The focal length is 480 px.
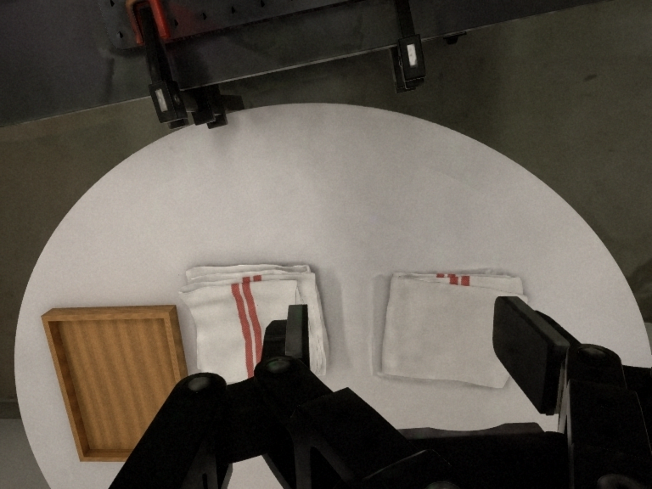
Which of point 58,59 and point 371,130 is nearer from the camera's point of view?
point 58,59

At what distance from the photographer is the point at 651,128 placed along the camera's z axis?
1.210m

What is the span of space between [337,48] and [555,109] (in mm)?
1007

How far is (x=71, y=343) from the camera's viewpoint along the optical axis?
672mm

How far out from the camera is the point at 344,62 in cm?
123.0

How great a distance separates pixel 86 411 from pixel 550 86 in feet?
4.044

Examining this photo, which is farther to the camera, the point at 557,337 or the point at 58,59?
the point at 58,59

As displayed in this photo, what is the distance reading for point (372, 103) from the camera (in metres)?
1.254

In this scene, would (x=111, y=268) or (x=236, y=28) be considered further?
(x=111, y=268)

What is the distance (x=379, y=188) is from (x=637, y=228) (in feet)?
3.464

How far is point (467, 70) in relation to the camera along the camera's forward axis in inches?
47.60

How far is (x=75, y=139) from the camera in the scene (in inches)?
53.43

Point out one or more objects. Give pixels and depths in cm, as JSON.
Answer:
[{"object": "wooden tray wall", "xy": [82, 451], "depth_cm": 70.8}]

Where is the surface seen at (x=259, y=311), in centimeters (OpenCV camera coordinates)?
(-8.5, 8.5, 60.6)

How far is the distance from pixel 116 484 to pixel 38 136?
1.547 m

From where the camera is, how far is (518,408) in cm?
65.0

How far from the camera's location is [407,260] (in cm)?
60.1

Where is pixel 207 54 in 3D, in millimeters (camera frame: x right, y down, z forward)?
(-105, -169, 422)
